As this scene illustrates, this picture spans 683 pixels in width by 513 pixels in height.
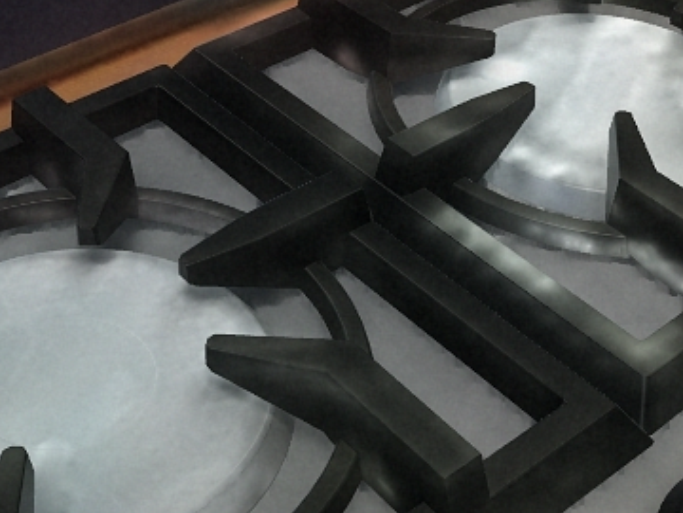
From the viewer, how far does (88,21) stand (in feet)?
1.146

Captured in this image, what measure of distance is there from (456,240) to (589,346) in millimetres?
35

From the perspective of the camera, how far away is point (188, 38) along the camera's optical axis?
0.352m

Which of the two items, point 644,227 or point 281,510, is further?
point 644,227

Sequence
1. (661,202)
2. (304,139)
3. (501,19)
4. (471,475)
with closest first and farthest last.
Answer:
(471,475)
(661,202)
(304,139)
(501,19)

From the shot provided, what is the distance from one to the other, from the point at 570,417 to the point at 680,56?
4.96 inches

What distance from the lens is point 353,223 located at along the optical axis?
250 millimetres

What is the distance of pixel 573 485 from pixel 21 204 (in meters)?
0.123

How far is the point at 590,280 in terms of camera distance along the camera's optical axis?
10.09 inches

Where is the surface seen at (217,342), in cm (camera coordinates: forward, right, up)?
(21.6, -2.0, -1.4)

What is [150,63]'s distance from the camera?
34.3 centimetres

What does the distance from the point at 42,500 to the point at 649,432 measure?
10.2cm

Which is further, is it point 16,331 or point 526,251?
point 526,251

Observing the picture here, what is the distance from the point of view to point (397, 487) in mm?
208

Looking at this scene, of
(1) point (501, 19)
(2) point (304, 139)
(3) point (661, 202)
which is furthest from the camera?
(1) point (501, 19)

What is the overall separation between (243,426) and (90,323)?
37mm

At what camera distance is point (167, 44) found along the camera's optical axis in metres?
0.350

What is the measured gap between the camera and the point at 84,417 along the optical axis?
0.721 feet

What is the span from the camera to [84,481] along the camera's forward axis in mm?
210

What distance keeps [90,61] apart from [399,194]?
4.72 inches

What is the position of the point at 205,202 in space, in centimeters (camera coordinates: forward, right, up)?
(26.2, -2.7, 1.1)

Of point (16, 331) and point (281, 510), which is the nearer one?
point (281, 510)

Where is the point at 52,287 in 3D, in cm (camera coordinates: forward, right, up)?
(24.4, -5.4, -0.6)
